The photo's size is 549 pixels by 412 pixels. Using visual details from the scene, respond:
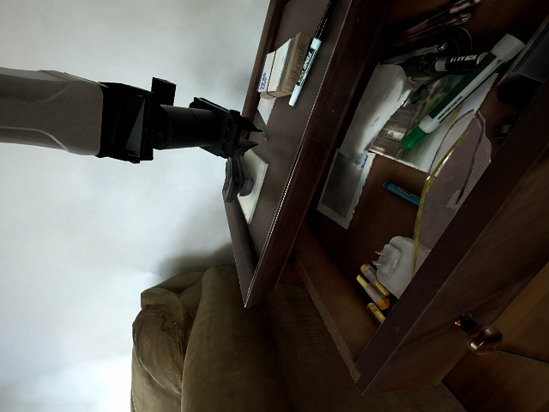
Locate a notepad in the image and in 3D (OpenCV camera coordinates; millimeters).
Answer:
[286, 73], at (18, -208, 374)

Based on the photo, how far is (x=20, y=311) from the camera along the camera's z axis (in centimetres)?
74.2

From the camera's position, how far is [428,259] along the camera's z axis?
17.4 cm

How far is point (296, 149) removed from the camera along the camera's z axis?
33.2 cm

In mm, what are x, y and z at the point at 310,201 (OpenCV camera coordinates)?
(49, -6, 322)

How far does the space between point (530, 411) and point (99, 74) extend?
123.5 cm

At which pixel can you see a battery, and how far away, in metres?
(368, 271), 0.297 metres

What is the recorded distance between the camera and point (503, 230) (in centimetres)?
15.1

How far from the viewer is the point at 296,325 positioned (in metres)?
0.677

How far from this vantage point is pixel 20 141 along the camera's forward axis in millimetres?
179

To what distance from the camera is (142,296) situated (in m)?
0.682

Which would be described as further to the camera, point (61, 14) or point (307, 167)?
point (61, 14)

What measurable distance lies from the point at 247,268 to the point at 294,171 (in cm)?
19.0

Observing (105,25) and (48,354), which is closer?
(105,25)

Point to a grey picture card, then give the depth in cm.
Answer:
[337,207], 39.5 cm

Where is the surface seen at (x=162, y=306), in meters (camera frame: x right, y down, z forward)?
(-0.309, 0.278, 0.658)

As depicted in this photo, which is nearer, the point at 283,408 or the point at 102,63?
the point at 283,408

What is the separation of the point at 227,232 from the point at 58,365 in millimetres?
800

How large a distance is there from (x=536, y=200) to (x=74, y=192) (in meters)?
0.850

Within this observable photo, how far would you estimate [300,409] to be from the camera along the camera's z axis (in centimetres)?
47.8
